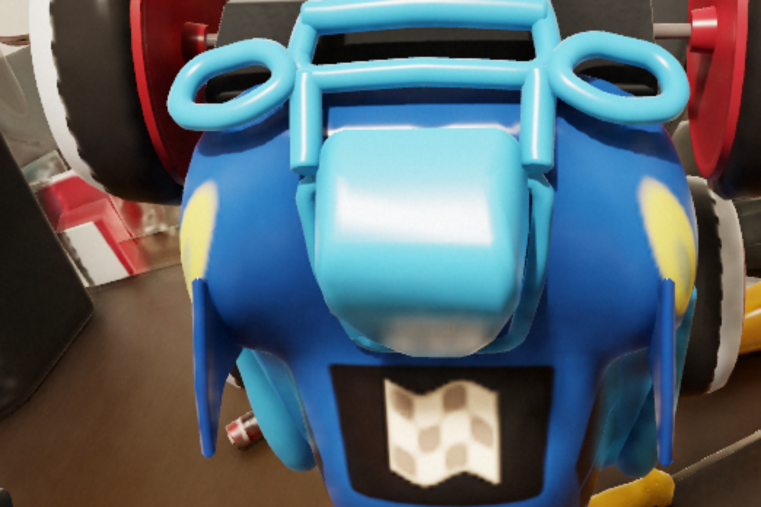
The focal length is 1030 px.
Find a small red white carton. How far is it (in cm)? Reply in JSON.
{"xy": [82, 241], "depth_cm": 74.8}
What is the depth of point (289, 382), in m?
0.177
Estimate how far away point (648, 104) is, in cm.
11.9
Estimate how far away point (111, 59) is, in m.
0.135
